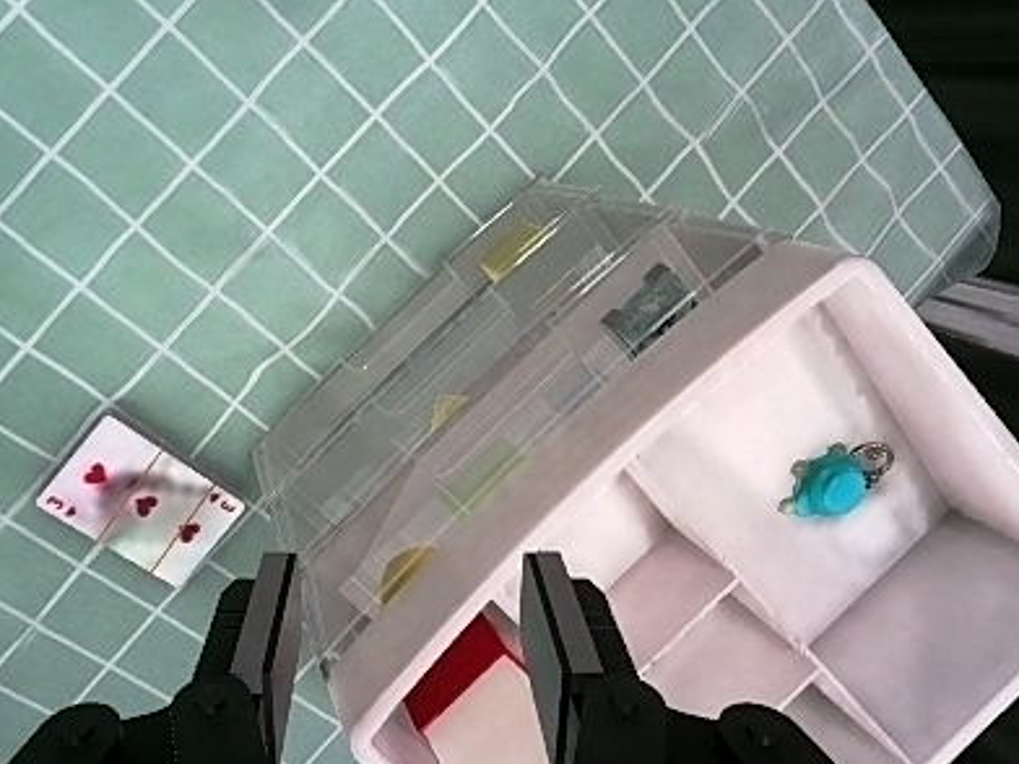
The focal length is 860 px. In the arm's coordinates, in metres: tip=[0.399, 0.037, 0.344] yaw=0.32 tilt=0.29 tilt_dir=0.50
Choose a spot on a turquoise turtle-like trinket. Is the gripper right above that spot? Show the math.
Turquoise turtle-like trinket: pixel (843, 487)
Where the gripper would land: (245, 299)
Error right in the image ≈ 0.180 m
Error up in the image ≈ -0.033 m
Image right, in the arm's axes = (cos(yaw), sin(yaw)) = (cos(0.32), sin(0.32)) = (0.949, 0.315)
Image up, in the arm's axes = (-sin(yaw), cos(yaw)) = (-0.315, 0.949)
Move = error right × image right + error up × image up = 0.180 × (0.949, 0.315) + (-0.033) × (-0.315, 0.949) = (0.181, 0.025) m
New position = tip + move = (0.399, 0.037) + (0.181, 0.025) = (0.580, 0.062) m
Length of the move = √(0.181² + 0.025²) = 0.183 m
Lined up (within 0.02 m)? 0.183 ≥ 0.02, so no
